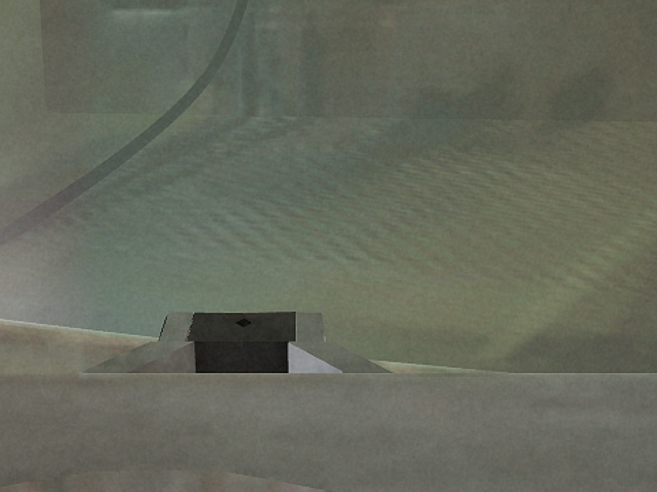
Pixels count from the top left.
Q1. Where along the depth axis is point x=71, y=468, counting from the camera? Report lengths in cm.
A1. It's 11.8 cm away.

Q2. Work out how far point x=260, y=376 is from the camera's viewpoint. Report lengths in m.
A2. It's about 0.143 m away.

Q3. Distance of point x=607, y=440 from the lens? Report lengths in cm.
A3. It's about 12.6 cm away.

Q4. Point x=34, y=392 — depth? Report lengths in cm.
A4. Point x=34, y=392 sits about 13.5 cm away.

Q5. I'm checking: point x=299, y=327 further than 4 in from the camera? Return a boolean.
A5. True

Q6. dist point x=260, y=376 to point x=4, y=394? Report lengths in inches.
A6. About 1.3 in.

